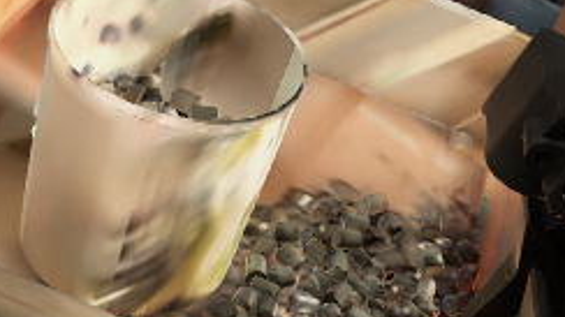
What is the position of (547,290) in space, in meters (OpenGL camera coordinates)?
(0.084, -0.042, -0.356)

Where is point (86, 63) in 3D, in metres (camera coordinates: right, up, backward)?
(-0.081, 0.039, -0.483)

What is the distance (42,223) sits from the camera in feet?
1.498

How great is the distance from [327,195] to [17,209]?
0.150 metres

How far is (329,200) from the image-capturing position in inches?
21.50

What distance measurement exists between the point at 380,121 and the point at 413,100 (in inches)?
1.00

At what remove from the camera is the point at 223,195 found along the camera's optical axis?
1.430ft

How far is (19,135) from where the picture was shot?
0.541m

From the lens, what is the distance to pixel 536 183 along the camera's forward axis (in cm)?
32.5

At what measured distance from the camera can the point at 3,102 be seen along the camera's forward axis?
557 millimetres

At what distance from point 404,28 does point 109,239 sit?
9.49 inches

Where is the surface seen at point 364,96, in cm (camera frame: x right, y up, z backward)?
(4.6, 3.5, -64.2)

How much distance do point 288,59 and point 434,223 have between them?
134mm

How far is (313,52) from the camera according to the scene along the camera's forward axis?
0.641 meters

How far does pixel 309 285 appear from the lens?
496 millimetres

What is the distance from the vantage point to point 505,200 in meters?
0.599

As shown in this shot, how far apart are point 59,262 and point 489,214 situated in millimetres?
233
